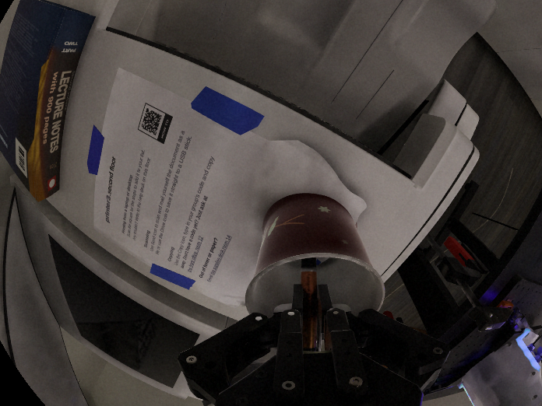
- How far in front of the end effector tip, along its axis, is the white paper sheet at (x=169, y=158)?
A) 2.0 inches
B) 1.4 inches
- B
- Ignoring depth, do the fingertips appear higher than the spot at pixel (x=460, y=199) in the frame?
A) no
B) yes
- A
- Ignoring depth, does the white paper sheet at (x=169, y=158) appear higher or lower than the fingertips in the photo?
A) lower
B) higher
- B
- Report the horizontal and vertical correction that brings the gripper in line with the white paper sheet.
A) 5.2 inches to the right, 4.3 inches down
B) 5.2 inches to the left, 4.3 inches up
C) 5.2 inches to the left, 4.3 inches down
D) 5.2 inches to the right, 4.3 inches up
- B
